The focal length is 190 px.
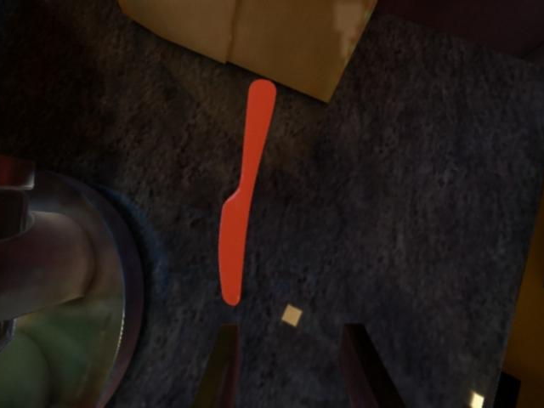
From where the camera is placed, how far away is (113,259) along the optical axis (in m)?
0.12

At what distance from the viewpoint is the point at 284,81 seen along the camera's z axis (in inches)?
5.89

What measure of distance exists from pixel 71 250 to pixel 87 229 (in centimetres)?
1.8

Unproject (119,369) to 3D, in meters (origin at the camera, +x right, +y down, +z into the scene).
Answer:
(-0.090, 0.098, 0.117)

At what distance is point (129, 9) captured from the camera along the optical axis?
152 mm

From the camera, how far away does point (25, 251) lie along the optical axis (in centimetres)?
9.0

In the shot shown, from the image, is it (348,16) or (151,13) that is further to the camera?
(151,13)

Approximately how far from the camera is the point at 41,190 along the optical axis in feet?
0.42

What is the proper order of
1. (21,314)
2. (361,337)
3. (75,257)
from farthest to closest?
(75,257)
(21,314)
(361,337)

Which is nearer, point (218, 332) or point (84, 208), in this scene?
point (218, 332)

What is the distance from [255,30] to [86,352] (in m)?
0.22

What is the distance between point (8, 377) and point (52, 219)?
0.08m

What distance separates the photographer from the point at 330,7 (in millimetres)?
91

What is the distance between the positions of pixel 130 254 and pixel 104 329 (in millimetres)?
42

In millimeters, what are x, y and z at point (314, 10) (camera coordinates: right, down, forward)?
(23, -98, 96)

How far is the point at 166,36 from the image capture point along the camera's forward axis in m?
0.16

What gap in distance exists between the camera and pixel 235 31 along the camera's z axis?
12.9 centimetres

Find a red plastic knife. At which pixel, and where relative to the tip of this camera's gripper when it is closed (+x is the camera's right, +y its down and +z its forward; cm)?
(235, 244), offset (-3.3, -2.5, 6.1)
